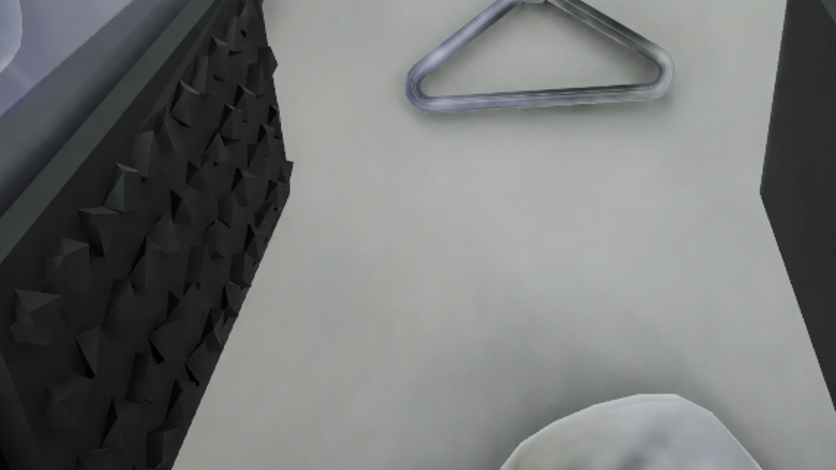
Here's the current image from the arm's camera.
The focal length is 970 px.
How far do I need to slide sideways to line up with the spot at (478, 169)?
10 millimetres to the left
Tell me the along-axis distance from the gripper's tips to the spot at (734, 229).
67 millimetres
How far to the side of the end effector does the spot at (734, 229) lie?
38 millimetres to the right
How far forward must the end effector still travel before its fingertips draw even with the spot at (478, 169)?
70 millimetres
